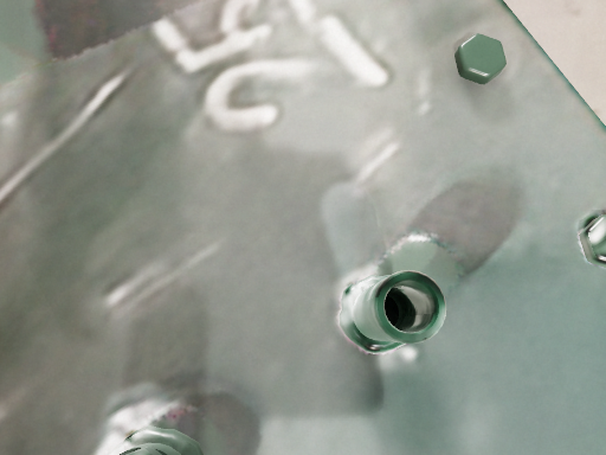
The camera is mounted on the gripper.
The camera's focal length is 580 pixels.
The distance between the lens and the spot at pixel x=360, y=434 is 173 millimetres.
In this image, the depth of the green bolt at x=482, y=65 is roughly 198 millimetres.
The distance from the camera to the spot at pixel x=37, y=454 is 169 millimetres.
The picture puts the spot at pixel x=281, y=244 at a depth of 187 millimetres.
